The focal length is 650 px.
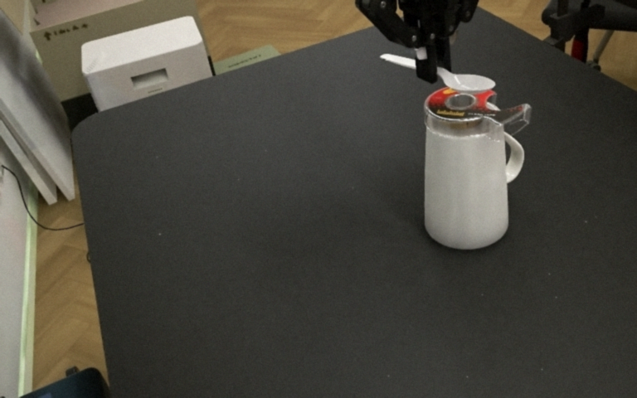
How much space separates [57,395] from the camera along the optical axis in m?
0.924

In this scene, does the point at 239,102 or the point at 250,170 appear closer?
the point at 250,170

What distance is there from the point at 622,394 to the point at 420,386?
0.503 ft

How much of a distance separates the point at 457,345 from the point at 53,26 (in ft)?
6.280

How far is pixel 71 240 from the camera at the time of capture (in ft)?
6.569

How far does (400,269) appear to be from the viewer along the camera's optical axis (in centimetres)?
63.4

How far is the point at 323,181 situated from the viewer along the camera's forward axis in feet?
2.524

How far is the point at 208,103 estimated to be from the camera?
3.180ft

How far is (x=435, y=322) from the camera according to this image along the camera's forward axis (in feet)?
1.891

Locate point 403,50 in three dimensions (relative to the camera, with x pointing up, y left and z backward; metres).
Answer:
(0.233, -0.133, -1.009)

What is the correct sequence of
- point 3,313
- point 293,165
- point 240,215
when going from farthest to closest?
point 3,313 → point 293,165 → point 240,215

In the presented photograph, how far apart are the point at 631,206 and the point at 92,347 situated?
1378mm

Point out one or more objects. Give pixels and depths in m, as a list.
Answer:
- clear tape dispenser [461, 118]: 0.563 m
- white plastic spoon [484, 85]: 0.545 m
- white mug [464, 197]: 0.604 m

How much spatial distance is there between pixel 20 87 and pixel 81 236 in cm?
58.1

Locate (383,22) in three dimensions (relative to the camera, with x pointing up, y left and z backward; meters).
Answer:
(0.140, -0.052, -0.511)

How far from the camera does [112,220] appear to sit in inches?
30.42

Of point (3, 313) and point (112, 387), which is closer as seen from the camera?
point (112, 387)

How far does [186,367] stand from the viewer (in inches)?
22.79
